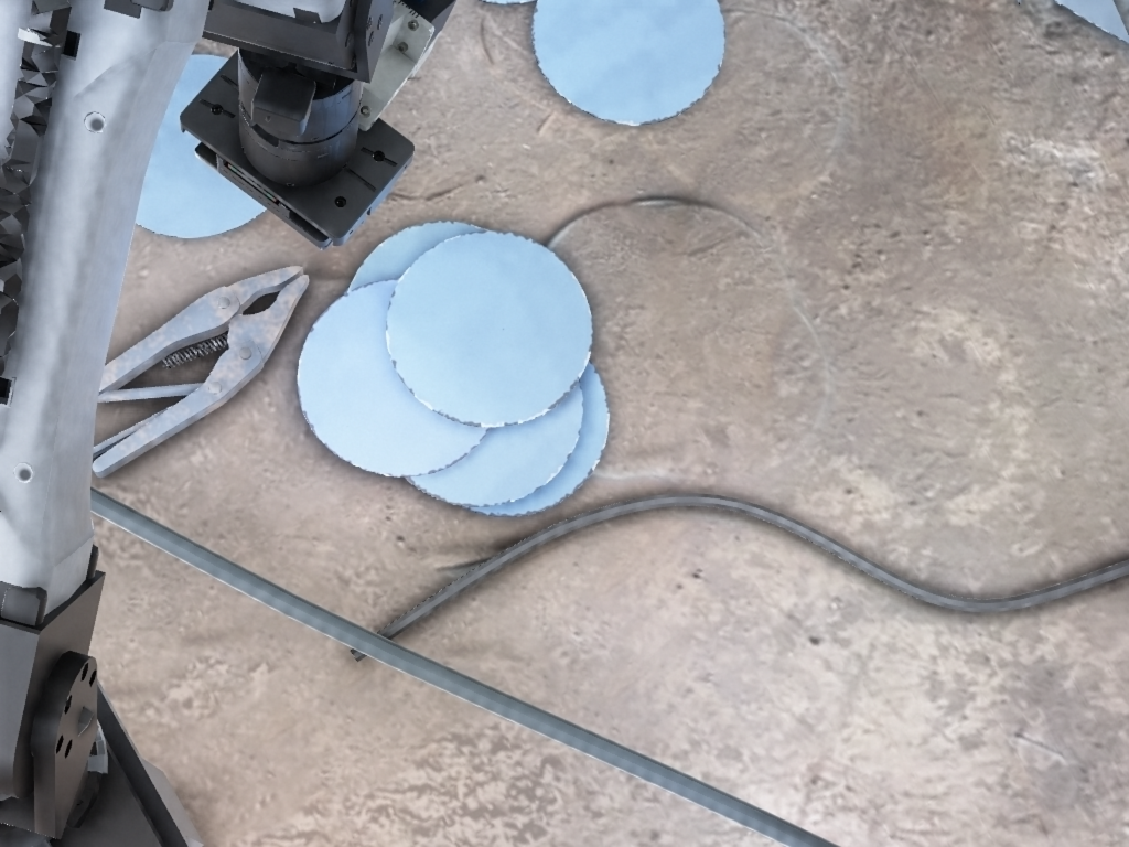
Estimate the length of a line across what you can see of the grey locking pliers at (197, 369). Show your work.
True size ≈ 5.6 cm
Opposite edges: (165, 324), (222, 404)
Apparent size = √((222 − 165)² + (404 − 324)²) = 98 px
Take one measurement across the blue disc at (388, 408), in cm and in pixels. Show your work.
True size ≈ 11.4 cm
Opposite edges: (327, 307), (428, 474)
Apparent size = √((428 − 327)² + (474 − 307)²) = 195 px
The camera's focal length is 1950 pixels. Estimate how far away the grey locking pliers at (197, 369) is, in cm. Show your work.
Depth = focal length × true size / apparent size = 1950 × 5.6 / 98 = 111.4 cm
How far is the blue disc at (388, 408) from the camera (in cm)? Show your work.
Depth = focal length × true size / apparent size = 1950 × 11.4 / 195 = 114.0 cm
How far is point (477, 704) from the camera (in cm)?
105.3
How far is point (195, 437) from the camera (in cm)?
109.9
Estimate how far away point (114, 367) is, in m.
1.092
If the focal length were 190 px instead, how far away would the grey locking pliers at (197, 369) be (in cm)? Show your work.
Depth = focal length × true size / apparent size = 190 × 5.6 / 98 = 10.9 cm
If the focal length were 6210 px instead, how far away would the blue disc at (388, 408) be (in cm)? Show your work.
Depth = focal length × true size / apparent size = 6210 × 11.4 / 195 = 363.0 cm
